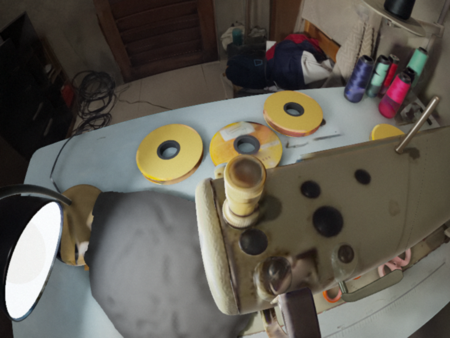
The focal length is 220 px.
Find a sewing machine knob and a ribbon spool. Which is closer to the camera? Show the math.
Sewing machine knob: at (241, 193), depth ≈ 6.9 cm
Ribbon spool: at (151, 145), depth ≈ 37.9 cm
Compare the depths: 6.9 < 37.9
Closer to the camera: sewing machine knob
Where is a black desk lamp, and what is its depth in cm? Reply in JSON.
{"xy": [68, 227], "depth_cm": 29.7}
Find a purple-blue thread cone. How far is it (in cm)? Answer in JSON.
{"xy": [356, 82], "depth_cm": 39.8}
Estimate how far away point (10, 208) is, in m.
0.097
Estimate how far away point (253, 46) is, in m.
1.547
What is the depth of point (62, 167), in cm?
38.5
